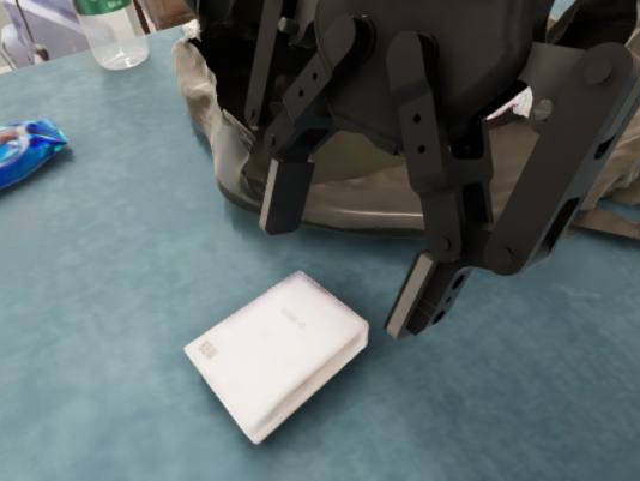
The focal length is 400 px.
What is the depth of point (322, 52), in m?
0.14
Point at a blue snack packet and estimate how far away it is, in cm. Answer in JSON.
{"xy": [14, 150], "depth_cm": 33.0}
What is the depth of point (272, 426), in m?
0.18
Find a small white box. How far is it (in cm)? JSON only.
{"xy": [248, 348], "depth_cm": 19.2}
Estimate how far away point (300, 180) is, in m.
0.20
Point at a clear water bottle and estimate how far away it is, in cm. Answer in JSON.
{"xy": [119, 29], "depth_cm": 44.5}
